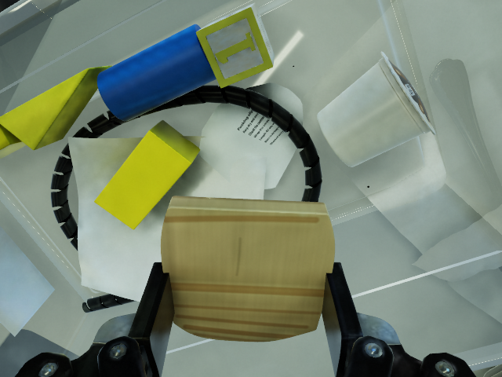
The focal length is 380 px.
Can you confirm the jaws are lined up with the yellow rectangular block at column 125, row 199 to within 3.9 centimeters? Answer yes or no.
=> No
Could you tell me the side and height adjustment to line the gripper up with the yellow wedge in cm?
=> Left: 11.1 centimeters, then up: 4.1 centimeters
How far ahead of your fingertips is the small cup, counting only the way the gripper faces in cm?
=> About 5.9 centimeters
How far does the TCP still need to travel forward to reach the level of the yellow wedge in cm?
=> About 7.6 centimeters
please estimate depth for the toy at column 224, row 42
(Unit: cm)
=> About 18.3 centimeters
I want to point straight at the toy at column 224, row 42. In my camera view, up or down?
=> Up
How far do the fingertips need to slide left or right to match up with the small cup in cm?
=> Right: 5.9 centimeters
